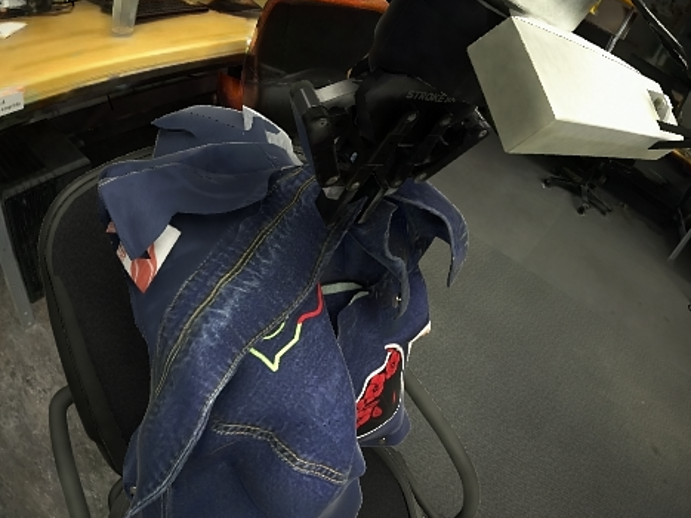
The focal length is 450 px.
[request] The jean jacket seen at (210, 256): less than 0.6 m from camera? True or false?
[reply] True
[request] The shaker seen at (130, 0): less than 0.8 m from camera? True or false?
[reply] False
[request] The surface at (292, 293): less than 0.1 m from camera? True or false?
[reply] False
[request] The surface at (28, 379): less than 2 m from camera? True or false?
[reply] True
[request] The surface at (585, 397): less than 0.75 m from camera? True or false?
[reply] False
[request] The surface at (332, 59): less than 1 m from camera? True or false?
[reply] False
